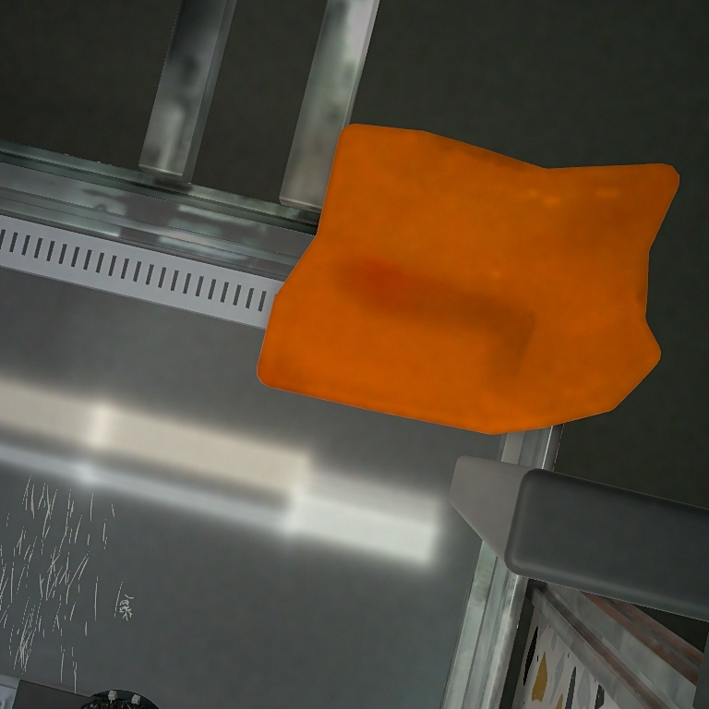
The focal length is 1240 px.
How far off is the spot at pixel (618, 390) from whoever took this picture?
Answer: 1004 millimeters
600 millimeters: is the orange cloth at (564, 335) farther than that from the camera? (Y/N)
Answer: Y
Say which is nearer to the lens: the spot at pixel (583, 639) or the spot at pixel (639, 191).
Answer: the spot at pixel (583, 639)
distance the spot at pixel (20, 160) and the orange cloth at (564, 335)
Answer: 489 millimeters
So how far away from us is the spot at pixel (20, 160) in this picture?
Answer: 1073 millimeters
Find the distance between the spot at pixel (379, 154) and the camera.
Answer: 1041 millimeters
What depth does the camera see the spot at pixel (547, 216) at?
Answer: 1033 millimeters
